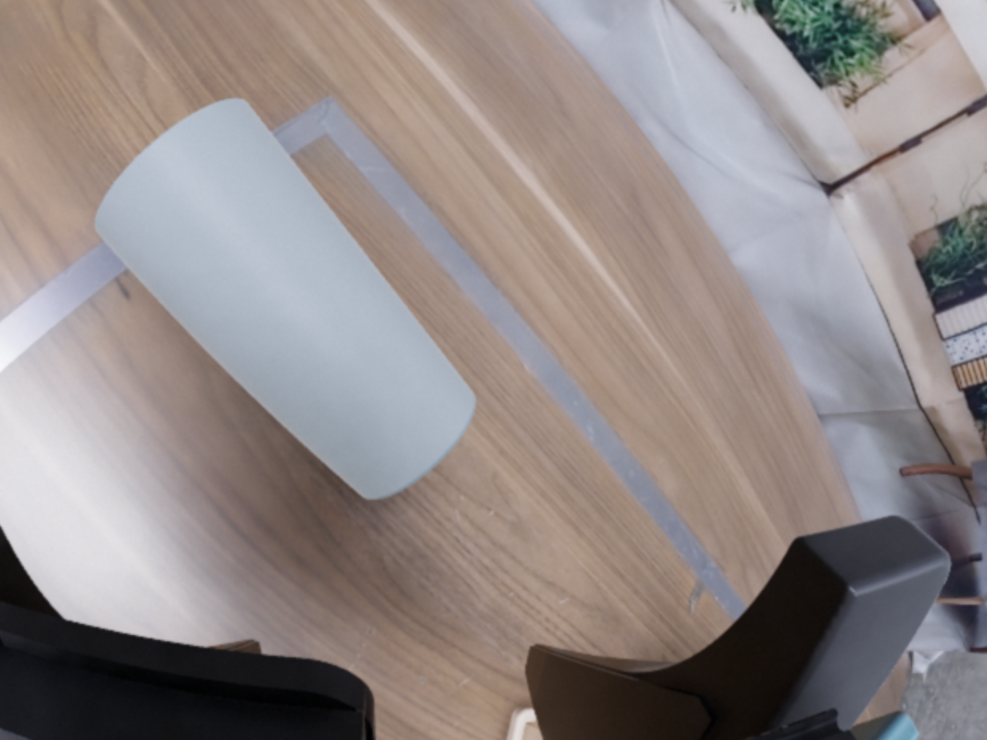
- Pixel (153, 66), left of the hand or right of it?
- Pixel (153, 66)? left.
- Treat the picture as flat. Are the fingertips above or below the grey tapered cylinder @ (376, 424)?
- In the picture, the fingertips are below the grey tapered cylinder @ (376, 424).
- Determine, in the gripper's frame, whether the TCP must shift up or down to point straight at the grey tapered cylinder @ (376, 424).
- Move up.
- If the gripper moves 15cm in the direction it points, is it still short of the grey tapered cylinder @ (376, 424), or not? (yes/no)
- no
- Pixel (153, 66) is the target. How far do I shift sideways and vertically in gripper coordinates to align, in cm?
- The gripper should go 14.2cm to the left and 19.3cm up.
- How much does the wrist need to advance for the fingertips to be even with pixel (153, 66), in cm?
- Around 20.9cm to go.
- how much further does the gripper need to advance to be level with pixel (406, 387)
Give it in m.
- It's 0.103m.
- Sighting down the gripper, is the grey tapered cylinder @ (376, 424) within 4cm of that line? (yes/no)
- yes
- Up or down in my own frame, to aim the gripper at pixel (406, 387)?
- Shift up.
